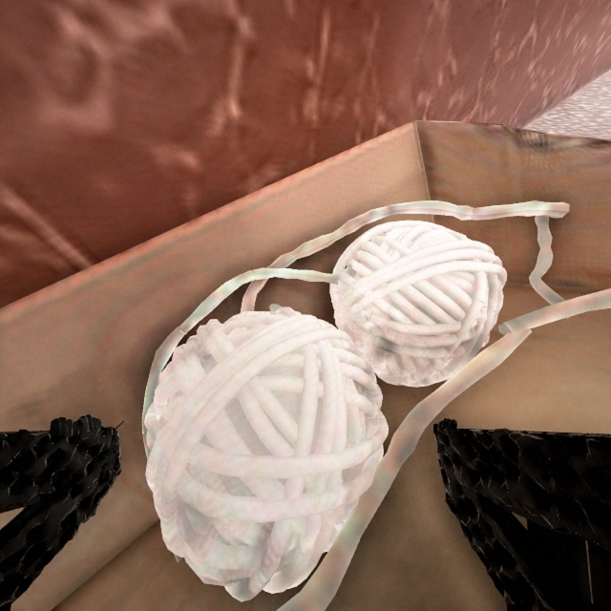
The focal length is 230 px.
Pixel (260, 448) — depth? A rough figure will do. I'd say 2 in.
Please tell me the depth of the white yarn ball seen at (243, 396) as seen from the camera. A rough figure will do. 2 in.
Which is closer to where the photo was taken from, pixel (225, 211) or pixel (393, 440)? The closer one is pixel (393, 440).
